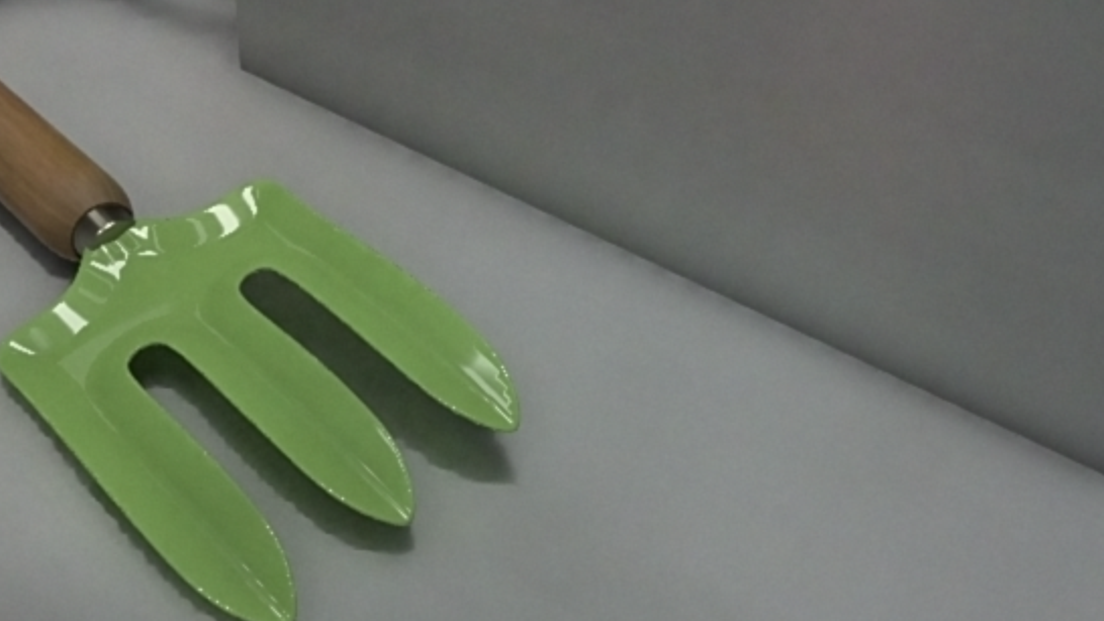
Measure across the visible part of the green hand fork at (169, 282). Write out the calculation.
True size ≈ 7.2 cm
Edge pixels: (31, 404), (281, 186)
Size in the image = √((281 - 31)² + (404 - 186)²) = 332 px
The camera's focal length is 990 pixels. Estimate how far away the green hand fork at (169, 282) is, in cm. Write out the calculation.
Depth = focal length × true size / size in the image = 990 × 7.2 / 332 = 21.5 cm
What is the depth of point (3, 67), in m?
0.29
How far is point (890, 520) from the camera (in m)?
0.20
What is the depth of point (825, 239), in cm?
22.1
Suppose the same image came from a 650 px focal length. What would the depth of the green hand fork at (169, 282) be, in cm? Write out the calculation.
Depth = focal length × true size / size in the image = 650 × 7.2 / 332 = 14.1 cm
